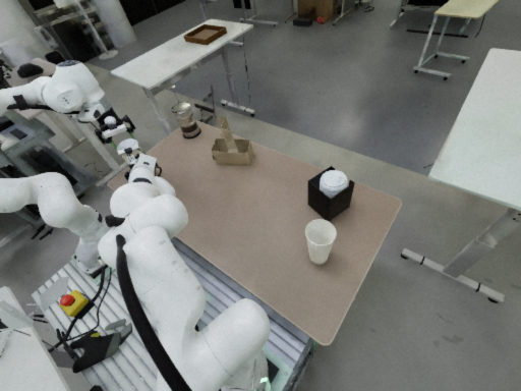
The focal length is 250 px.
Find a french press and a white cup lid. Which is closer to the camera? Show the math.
French press: at (190, 121), depth ≈ 131.9 cm
White cup lid: at (338, 182), depth ≈ 85.7 cm
Depths: 85.7 < 131.9
Answer: white cup lid
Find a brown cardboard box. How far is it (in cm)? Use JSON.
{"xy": [228, 146], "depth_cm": 110.5}
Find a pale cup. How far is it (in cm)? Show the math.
Location: (326, 236)
Edge pixels: (307, 244), (335, 238)
Span in the image = √((335 - 307)² + (244 - 238)²) = 29 px
Real span ≈ 9.1 cm
Distance = focal length · real span / span in the image = 250 · 9.1 / 29 = 78.4 cm
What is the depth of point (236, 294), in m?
0.970
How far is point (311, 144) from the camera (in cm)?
254.9
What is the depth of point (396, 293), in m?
1.586
